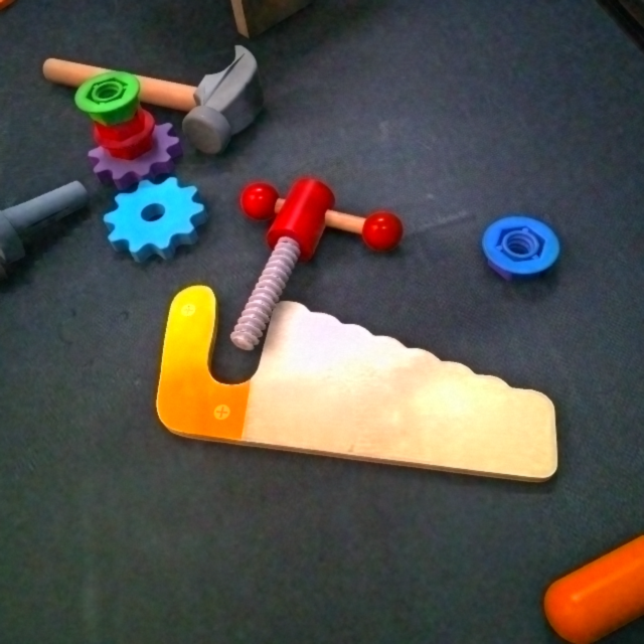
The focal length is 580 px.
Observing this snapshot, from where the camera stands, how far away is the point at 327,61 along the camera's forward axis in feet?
1.260

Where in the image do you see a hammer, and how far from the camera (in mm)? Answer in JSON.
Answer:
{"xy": [209, 110], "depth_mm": 323}

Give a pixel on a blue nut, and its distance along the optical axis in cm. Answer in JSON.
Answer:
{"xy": [543, 250], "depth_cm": 26.7}

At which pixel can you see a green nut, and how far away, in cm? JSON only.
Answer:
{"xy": [117, 98], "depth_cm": 30.4}

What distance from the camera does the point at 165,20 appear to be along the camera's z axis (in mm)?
430

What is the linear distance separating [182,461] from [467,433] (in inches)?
4.59

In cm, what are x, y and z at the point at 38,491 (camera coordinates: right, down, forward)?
(-11.7, 7.0, 23.9)

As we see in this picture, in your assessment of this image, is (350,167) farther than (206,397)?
Yes

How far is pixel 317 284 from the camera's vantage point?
0.934 ft

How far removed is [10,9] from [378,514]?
48.1 cm

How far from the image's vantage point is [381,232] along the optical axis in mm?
276

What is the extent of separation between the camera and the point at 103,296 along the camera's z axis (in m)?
0.293

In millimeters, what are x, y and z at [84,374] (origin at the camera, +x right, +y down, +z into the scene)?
(-110, 24, 268)

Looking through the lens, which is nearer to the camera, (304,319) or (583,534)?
(583,534)

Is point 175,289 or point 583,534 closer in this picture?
point 583,534

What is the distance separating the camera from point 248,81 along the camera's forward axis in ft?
1.098

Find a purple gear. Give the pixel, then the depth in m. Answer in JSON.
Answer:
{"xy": [170, 148], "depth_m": 0.338}

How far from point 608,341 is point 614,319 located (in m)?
0.013

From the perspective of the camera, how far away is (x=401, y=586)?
8.17 inches

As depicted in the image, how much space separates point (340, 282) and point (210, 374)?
77mm

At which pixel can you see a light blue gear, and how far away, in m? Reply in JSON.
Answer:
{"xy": [156, 238], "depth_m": 0.298}

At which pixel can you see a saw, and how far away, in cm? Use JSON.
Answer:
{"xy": [367, 396], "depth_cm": 24.2}

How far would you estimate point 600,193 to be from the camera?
30.0 cm
